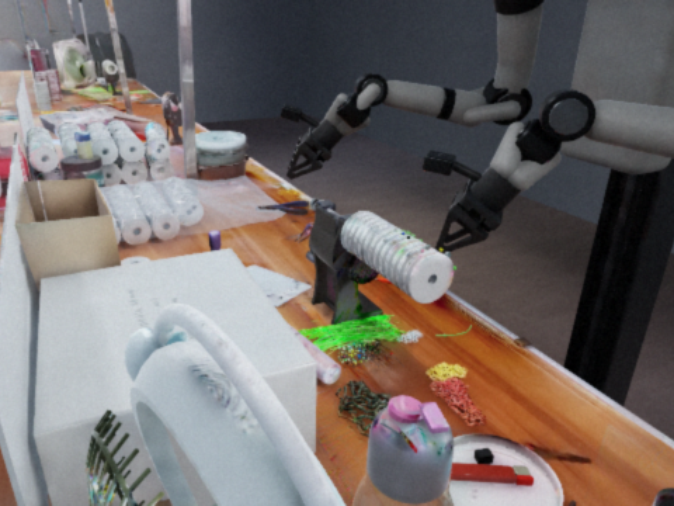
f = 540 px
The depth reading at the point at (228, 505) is 22.7 cm.
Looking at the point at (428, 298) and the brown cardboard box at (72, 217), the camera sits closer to the point at (428, 298).
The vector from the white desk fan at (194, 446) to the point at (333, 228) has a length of 51.4 cm.
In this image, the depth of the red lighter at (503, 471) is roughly 53.2 cm.
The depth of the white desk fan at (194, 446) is 24.2 cm.
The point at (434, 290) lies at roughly 59.4 cm from the camera.
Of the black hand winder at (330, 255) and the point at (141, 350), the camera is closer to the point at (141, 350).
